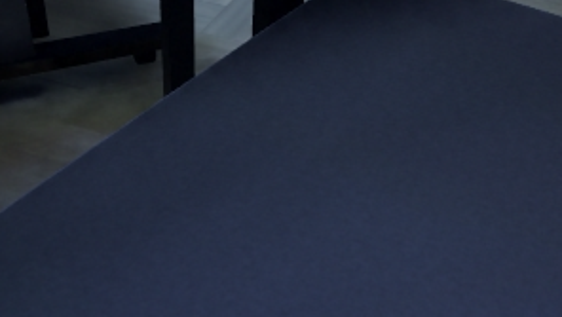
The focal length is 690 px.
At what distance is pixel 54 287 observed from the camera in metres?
0.25

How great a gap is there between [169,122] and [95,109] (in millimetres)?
827

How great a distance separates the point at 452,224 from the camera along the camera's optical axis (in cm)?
29.0

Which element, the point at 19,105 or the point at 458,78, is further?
the point at 19,105

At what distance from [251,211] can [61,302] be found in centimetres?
8.4

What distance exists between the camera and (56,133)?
1.08 metres

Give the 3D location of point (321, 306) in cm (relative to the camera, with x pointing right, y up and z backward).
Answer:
(1.5, -5.3, -24.9)

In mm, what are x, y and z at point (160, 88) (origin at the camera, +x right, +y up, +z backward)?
(-213, 124, -1209)

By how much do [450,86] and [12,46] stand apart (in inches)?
35.67

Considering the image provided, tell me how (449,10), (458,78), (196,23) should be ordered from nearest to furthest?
(458,78), (449,10), (196,23)

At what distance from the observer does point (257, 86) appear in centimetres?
38.5

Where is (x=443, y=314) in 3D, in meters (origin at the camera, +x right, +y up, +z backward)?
(0.058, -0.056, -0.251)

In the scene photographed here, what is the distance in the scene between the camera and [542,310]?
256 millimetres

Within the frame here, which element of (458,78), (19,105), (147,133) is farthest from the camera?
(19,105)

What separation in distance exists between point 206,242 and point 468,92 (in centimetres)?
18.0

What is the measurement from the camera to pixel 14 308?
0.24 meters

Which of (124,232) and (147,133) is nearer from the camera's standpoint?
(124,232)

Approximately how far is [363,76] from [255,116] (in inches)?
2.79

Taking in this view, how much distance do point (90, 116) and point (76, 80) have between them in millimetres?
121

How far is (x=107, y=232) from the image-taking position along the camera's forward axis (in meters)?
0.28

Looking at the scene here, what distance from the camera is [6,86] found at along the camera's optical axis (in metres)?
1.18

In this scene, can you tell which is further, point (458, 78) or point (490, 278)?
point (458, 78)

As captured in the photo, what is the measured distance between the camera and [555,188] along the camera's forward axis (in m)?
0.31
